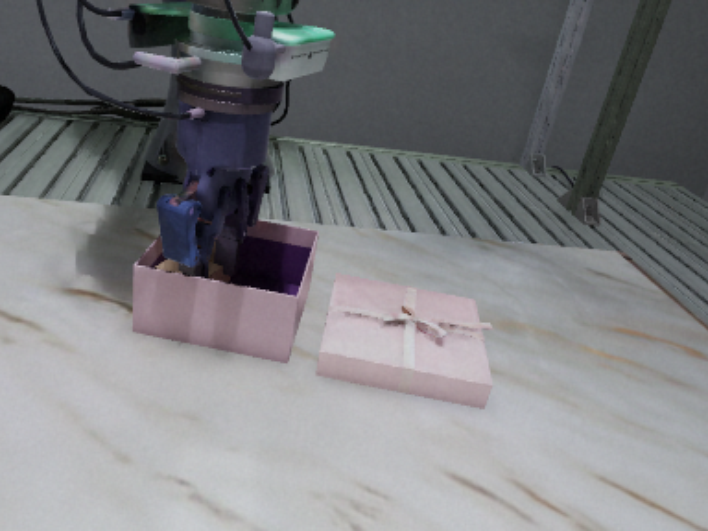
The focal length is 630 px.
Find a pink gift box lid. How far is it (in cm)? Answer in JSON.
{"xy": [373, 340], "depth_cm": 56.8}
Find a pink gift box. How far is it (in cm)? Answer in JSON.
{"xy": [207, 306], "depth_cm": 54.7}
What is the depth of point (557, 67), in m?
1.147
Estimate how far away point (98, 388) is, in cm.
49.9
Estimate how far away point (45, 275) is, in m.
0.634
